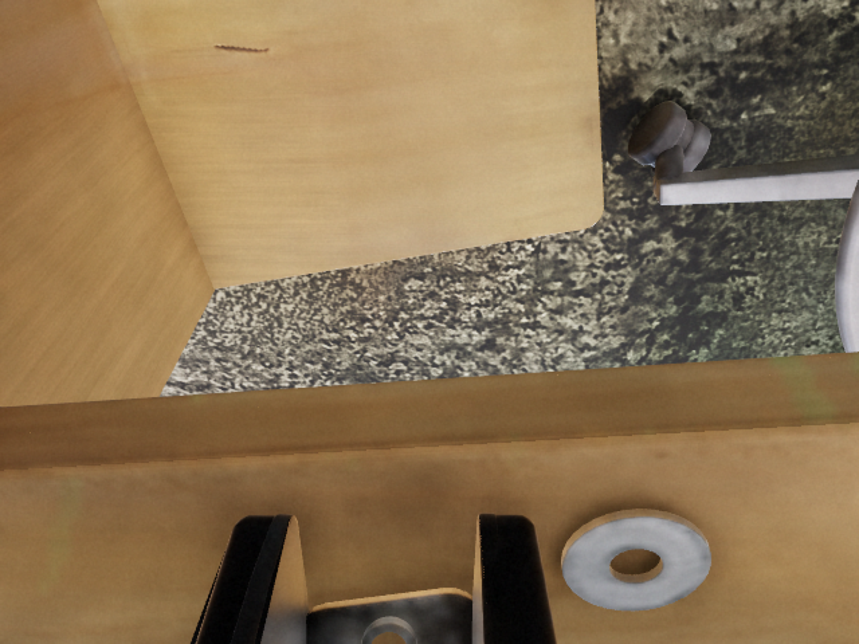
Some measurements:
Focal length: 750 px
Q1. you're the gripper. is the washer less than 0.7 inches from your fingertips? (Y/N)
A1. N

